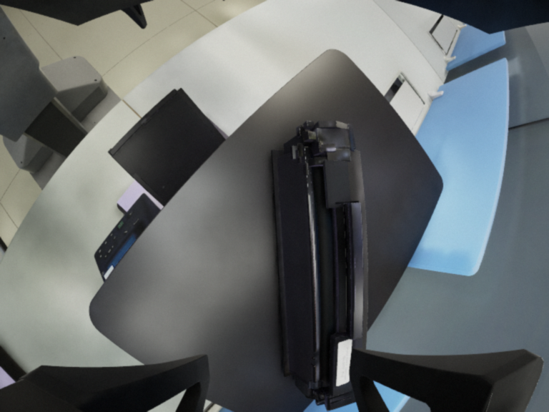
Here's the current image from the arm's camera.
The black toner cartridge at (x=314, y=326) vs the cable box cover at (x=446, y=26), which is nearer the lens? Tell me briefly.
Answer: The black toner cartridge is closer to the camera.
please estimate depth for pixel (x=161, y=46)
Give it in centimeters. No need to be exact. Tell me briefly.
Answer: Roughly 113 cm.
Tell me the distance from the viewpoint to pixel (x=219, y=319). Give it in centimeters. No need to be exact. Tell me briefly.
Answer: Estimated at 21 cm.
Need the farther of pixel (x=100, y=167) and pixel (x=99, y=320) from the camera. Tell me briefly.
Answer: Looks like pixel (x=100, y=167).
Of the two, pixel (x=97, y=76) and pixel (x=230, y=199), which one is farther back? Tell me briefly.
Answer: Pixel (x=97, y=76) is deeper.
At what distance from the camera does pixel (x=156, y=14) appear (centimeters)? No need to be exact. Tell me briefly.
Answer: It's about 112 cm away.
